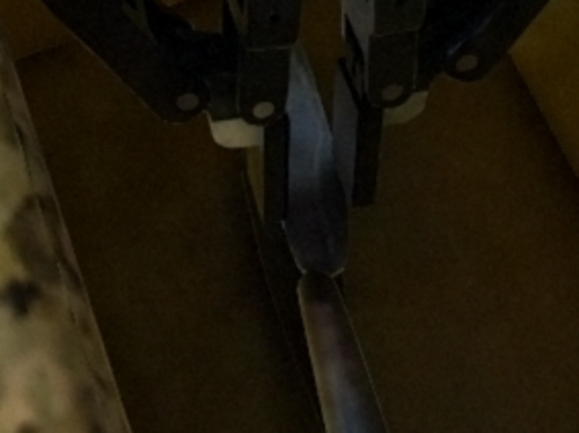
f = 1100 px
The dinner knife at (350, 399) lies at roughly 26.7 cm from the camera.
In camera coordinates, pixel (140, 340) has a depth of 34.3 cm.
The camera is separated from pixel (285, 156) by 27.8 cm.
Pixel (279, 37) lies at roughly 24.1 cm from the camera.
